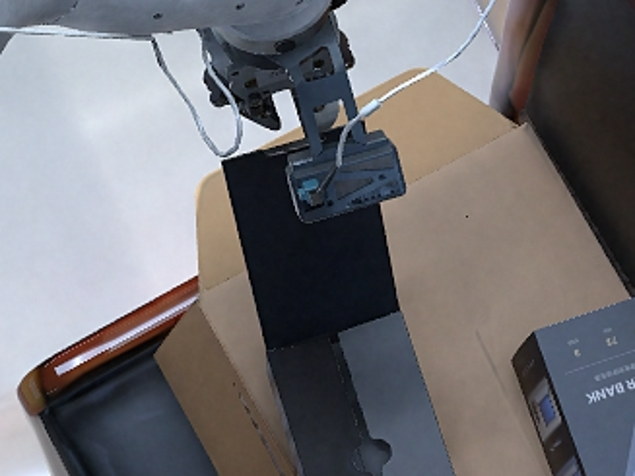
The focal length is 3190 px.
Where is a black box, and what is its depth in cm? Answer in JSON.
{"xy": [350, 274], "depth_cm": 210.5}
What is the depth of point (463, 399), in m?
2.206
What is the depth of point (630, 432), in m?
2.135
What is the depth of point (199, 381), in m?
2.250
